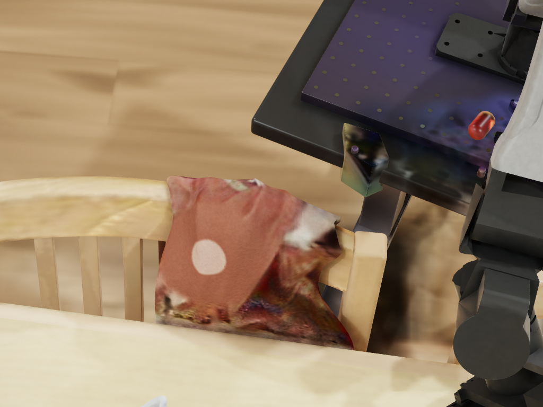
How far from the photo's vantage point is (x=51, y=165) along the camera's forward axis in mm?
2131

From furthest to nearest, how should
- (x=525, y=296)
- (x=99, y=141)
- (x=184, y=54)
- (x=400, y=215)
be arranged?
(x=184, y=54) > (x=99, y=141) > (x=400, y=215) > (x=525, y=296)

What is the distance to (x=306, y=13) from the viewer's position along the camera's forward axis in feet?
7.95

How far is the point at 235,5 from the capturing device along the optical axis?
242.4 cm

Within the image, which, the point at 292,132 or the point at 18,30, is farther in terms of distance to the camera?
the point at 18,30

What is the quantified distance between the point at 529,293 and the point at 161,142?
1441mm

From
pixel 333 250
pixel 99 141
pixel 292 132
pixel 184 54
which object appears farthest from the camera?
pixel 184 54

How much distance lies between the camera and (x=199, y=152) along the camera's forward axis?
7.123ft

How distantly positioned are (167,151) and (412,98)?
103.9cm

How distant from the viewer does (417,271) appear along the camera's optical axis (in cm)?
203.6

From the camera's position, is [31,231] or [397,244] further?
[397,244]

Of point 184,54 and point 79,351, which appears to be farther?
point 184,54

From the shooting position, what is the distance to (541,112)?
2.703 ft

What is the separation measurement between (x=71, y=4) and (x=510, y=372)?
178.8 centimetres

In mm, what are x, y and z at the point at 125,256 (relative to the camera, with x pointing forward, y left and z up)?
(1125, 151, -55)

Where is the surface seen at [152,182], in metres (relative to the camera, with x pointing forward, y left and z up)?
(1.070, 0.118, 0.021)

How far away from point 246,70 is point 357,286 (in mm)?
1297

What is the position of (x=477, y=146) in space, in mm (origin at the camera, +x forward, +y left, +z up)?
(1160, -221, 62)

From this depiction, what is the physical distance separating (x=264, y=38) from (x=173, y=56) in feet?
0.68

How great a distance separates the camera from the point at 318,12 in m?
1.28

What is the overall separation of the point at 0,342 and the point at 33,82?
126.1cm

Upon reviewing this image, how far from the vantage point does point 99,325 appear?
1.10m

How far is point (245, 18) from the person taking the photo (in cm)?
240.3
